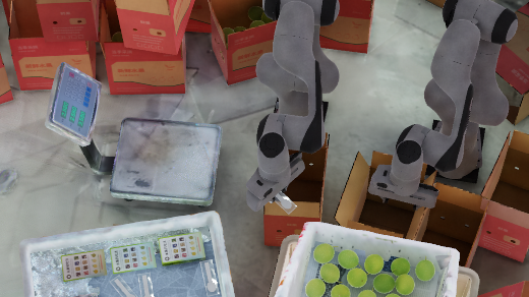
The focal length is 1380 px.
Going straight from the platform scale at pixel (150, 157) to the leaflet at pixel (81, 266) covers 0.55m.
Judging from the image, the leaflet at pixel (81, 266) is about 0.13m long.
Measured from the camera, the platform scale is 4.43m away.
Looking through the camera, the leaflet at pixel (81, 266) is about 4.03m away.
